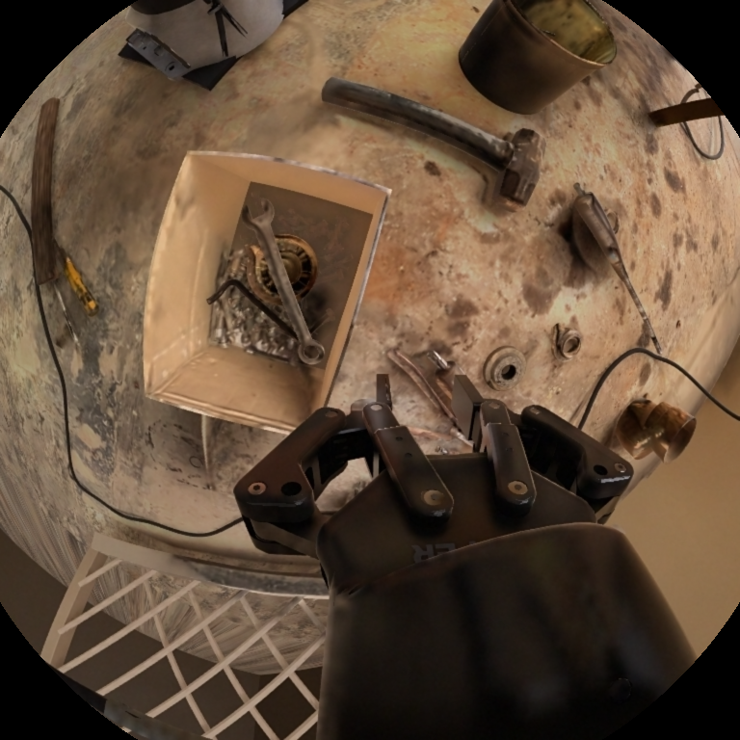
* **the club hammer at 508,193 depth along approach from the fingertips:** 12.4cm
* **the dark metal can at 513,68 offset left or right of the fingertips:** Right by 9.6cm
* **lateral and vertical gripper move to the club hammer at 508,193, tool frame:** Right by 10.1cm, then up by 14.4cm
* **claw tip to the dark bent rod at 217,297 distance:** 20.4cm
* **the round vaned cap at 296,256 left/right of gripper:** Left
